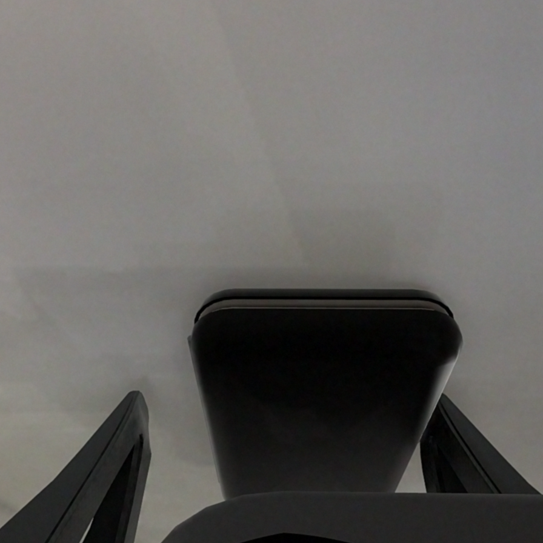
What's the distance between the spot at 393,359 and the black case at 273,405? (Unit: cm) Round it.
Best guess: 3 centimeters.

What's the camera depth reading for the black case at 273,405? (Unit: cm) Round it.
About 10 centimeters from the camera.

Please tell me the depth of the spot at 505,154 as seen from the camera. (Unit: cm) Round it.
It's about 8 centimeters away.

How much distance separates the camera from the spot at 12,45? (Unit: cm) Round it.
Somewhere near 7 centimeters.

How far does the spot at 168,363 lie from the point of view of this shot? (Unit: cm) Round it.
Close to 12 centimeters.

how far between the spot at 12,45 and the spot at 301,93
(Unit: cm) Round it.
roughly 5 centimeters

